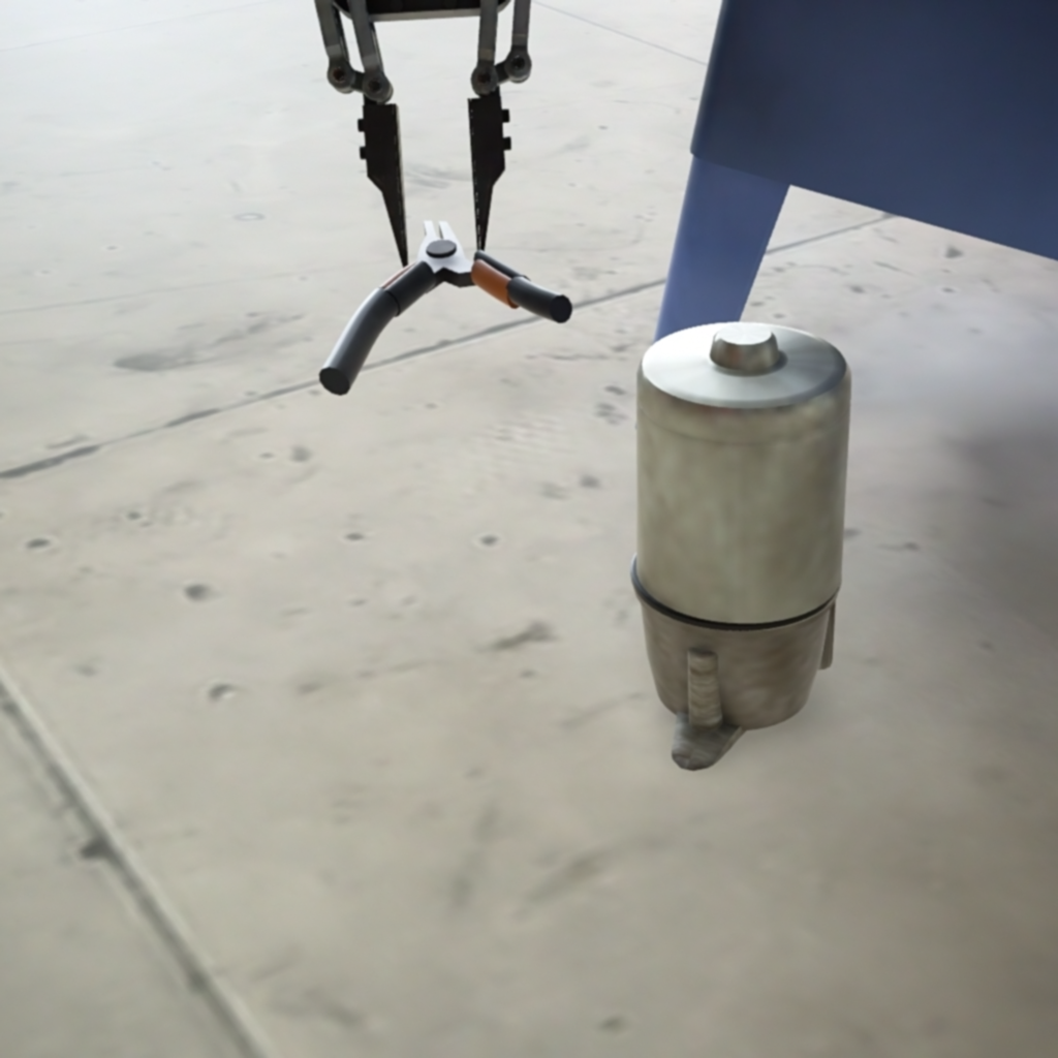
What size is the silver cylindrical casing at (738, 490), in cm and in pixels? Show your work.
Real size ≈ 8.2 cm
Opposite edges: (732, 622), (747, 323)
Apparent size = √((747 − 732)² + (622 − 323)²) = 299 px
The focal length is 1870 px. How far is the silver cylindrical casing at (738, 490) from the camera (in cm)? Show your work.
Distance = focal length × real size ÷ apparent size = 1870 × 8.2 ÷ 299 = 51.3 cm
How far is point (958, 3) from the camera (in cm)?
56.3
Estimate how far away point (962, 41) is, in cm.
56.5
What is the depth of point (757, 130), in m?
0.630
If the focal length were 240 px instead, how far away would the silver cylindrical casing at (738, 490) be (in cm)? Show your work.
Distance = focal length × real size ÷ apparent size = 240 × 8.2 ÷ 299 = 6.6 cm
